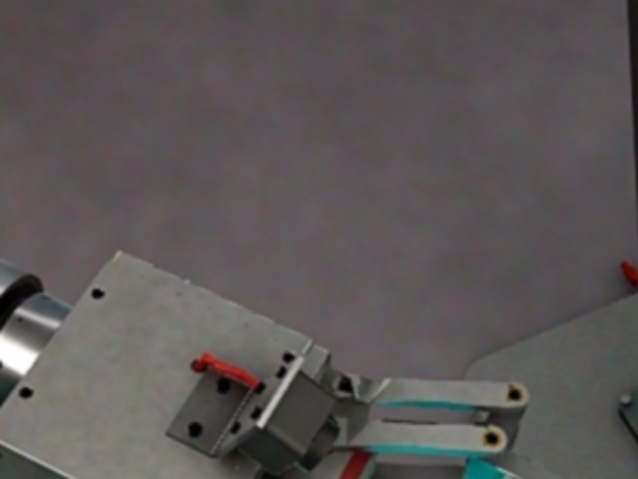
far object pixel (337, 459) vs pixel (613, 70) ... pixel (613, 70)
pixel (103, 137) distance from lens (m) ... 1.94
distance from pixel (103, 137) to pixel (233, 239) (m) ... 0.26
